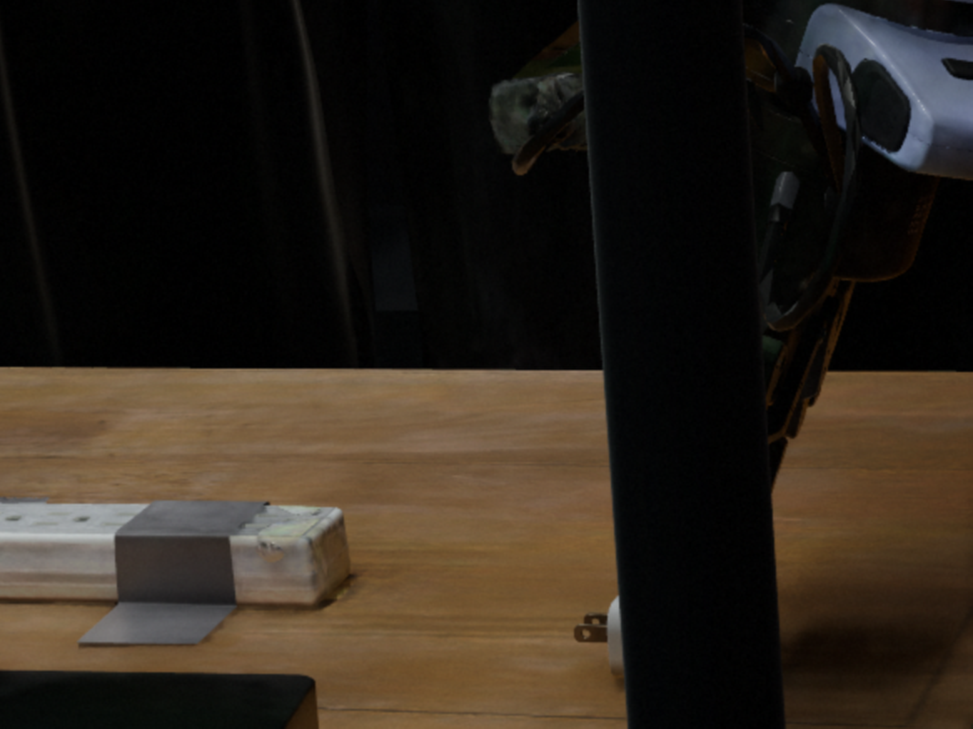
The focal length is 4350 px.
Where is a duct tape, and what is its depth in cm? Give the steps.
Pixel: (152, 553)
Edges: (115, 553), (235, 592)
Size in pixels = sqrt((235 - 115)^2 + (592 - 553)^2) = 126 px
Real size ≈ 4.9 cm
Depth = focal length * real size / size in pixels = 4350 * 4.9 / 126 = 169.2 cm
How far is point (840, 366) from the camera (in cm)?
194.4
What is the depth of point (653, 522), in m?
0.86
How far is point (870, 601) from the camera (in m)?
1.57
